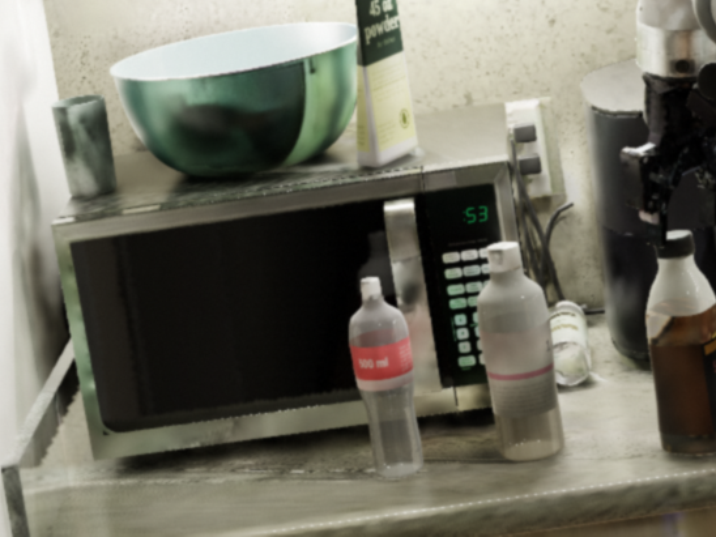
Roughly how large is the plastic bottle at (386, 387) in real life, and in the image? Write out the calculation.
Real size ~ 20.5 cm
Edges: (368, 277), (402, 477)
Size in pixels = sqrt((402 - 368)**2 + (477 - 277)**2) = 203 px
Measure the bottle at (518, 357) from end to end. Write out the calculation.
Real size ~ 22.0 cm
Edges: (502, 241), (533, 459)
Size in pixels = sqrt((533 - 502)**2 + (459 - 241)**2) = 220 px
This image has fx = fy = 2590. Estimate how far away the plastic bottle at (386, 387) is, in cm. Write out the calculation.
Depth = focal length * real size / size in pixels = 2590 * 20.5 / 203 = 261.6 cm
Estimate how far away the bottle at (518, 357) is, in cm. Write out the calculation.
Depth = focal length * real size / size in pixels = 2590 * 22.0 / 220 = 259.0 cm
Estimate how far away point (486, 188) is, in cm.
263.8
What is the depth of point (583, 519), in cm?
247.2
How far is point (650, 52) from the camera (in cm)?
240.3
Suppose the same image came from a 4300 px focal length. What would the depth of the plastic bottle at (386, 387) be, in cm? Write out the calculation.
Depth = focal length * real size / size in pixels = 4300 * 20.5 / 203 = 434.2 cm
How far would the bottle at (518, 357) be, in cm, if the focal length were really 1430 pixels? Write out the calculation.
Depth = focal length * real size / size in pixels = 1430 * 22.0 / 220 = 143.0 cm
